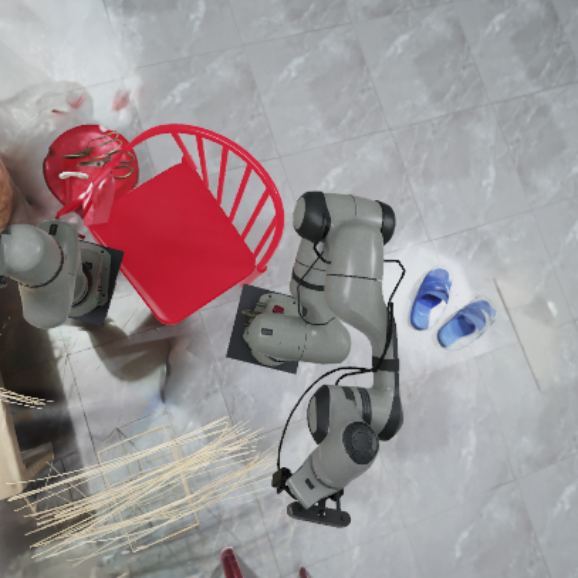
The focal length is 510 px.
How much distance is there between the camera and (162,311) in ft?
5.058

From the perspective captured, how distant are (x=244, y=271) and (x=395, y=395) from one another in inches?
29.57

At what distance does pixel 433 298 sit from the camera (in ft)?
6.894

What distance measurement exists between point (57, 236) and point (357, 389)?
73.4cm

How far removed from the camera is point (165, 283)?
61.23 inches

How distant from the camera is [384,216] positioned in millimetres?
1070

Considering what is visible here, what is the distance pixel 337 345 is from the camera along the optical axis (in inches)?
48.31

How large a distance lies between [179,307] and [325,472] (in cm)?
78.0

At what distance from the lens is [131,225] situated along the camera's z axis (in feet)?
5.098

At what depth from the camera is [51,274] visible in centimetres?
94.8

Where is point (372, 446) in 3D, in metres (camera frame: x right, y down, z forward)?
(0.144, 0.273, 0.902)

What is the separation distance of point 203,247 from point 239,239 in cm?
11.9

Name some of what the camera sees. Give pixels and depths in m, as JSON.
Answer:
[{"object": "blue slipper", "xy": [425, 300], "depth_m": 2.112}]

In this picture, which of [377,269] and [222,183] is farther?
[222,183]

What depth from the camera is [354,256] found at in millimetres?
966

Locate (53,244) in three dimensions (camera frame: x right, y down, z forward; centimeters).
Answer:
(-44.4, -8.3, 91.9)

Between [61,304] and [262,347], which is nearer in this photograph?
[61,304]

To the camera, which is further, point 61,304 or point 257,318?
point 257,318
